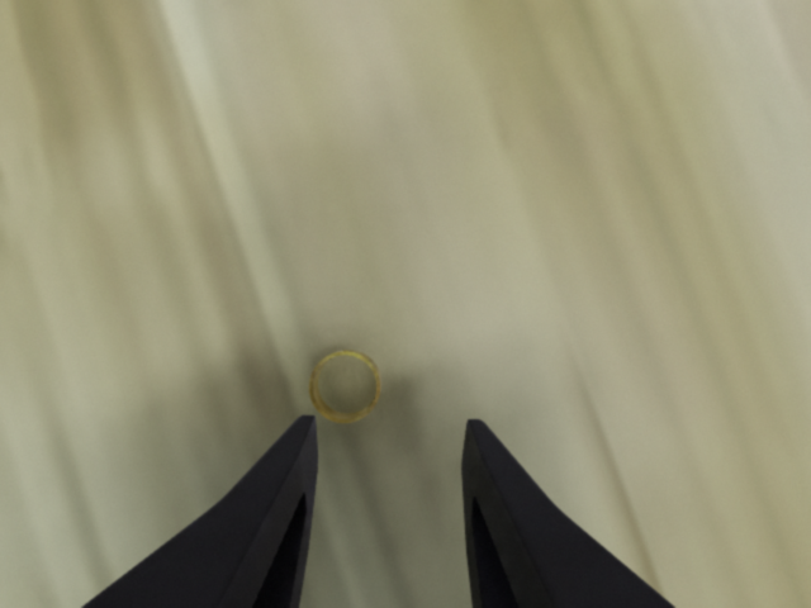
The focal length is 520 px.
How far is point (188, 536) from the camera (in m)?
0.063
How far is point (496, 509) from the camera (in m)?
0.078
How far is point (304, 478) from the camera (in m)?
0.093
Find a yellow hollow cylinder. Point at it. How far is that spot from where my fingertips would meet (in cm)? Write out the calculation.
Where the fingertips would meet: pixel (391, 439), depth ≈ 10.8 cm
Yellow hollow cylinder: pixel (313, 392), depth ≈ 14.0 cm
Ahead = object depth − fingertip depth = 14.0 − 10.8 = 3.2 cm
Right of the fingertips ≈ -2.2 cm
Down from the fingertips ≈ -0.5 cm
Distance = √(ahead² + right² + down²) = √(3.2² + (-2.2)² + (-0.5)²) = 3.9 cm
